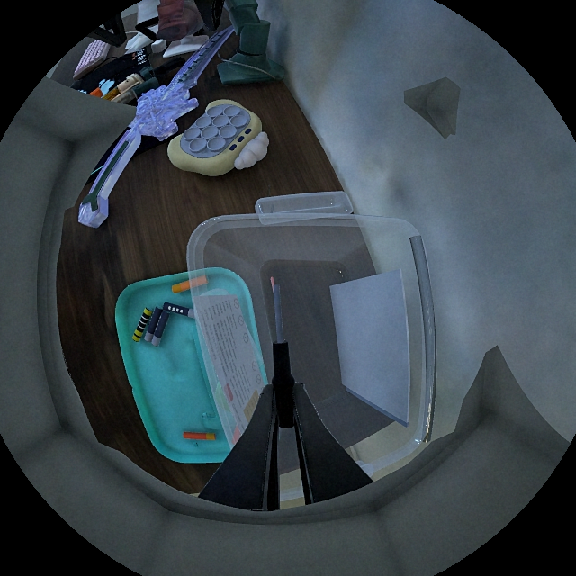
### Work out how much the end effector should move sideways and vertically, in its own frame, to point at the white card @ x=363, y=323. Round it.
8 centimetres right and 4 centimetres down.

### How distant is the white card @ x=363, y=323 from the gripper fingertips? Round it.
14 centimetres.

